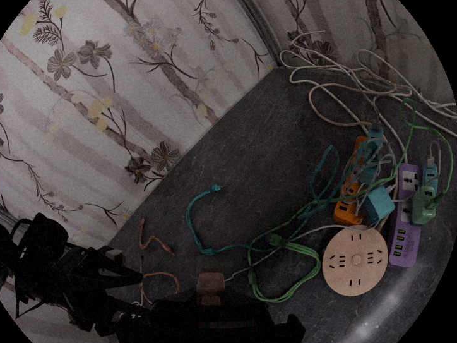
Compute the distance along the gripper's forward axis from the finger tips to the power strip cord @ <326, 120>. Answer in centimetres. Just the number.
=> 13.3
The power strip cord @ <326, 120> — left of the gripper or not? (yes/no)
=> No
